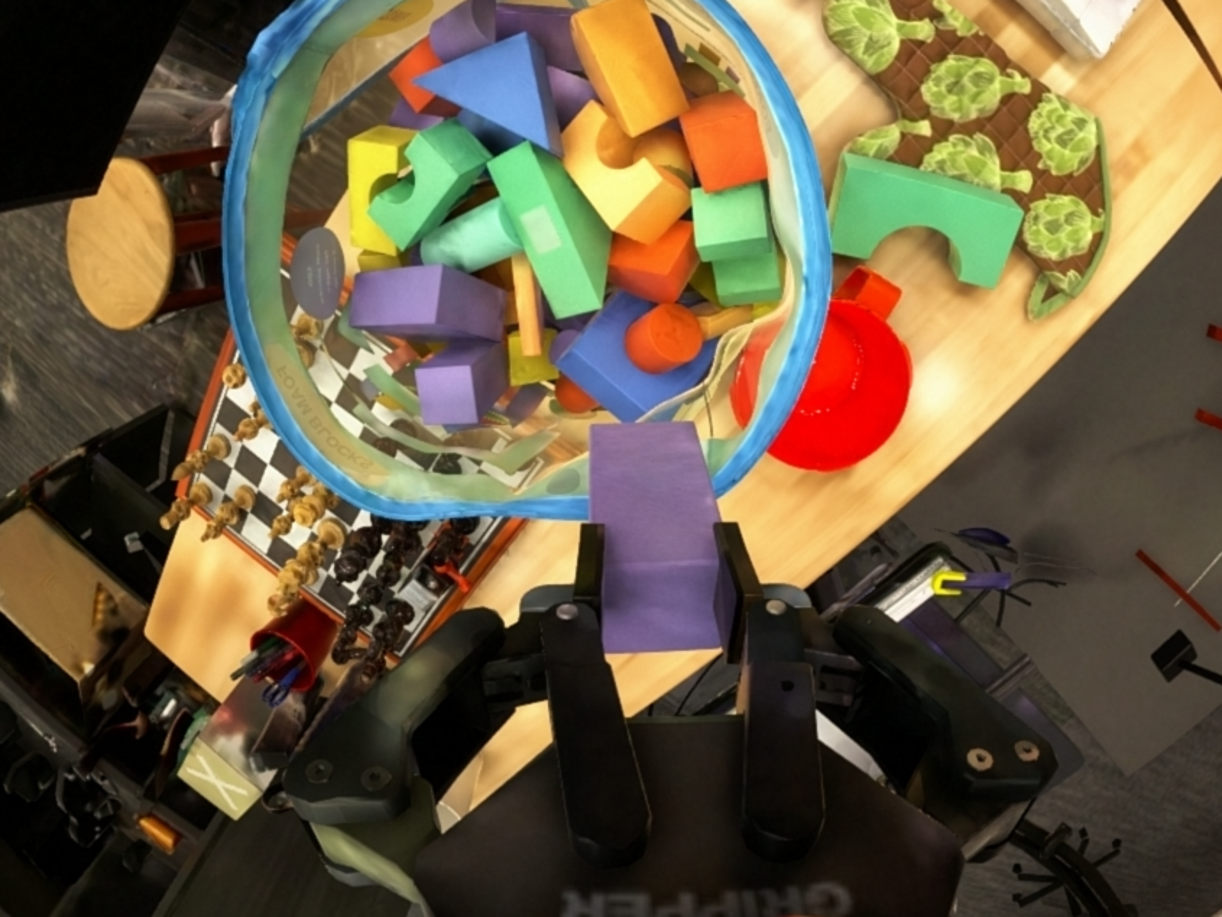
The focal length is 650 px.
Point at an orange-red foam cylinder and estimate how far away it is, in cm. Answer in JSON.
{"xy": [683, 339], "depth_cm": 37.0}
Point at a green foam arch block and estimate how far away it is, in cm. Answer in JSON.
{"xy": [864, 181], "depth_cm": 42.6}
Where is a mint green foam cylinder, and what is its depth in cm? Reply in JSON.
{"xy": [488, 245], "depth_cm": 35.7}
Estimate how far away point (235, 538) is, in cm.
69.0
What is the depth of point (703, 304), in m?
0.402
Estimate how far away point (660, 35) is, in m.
0.294
